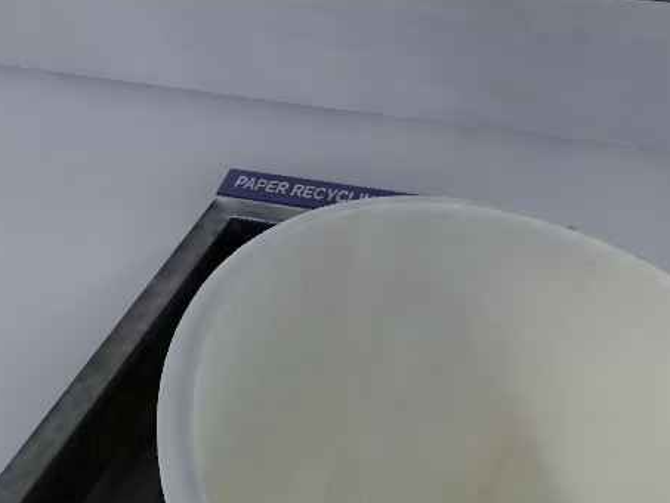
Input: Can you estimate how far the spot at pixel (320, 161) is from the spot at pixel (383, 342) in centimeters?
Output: around 47.2 centimetres
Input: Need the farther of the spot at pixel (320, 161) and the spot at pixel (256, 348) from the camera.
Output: the spot at pixel (320, 161)
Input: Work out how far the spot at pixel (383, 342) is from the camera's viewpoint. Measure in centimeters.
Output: around 13.9 centimetres
